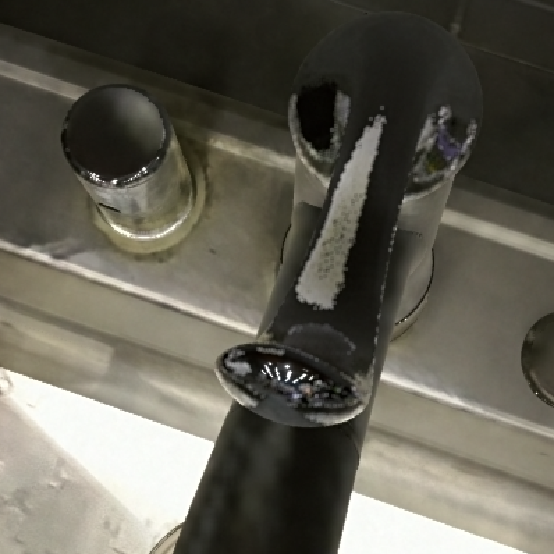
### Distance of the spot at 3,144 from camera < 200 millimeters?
No.

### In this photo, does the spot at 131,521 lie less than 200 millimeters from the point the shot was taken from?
No.

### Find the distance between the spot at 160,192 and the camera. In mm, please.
363

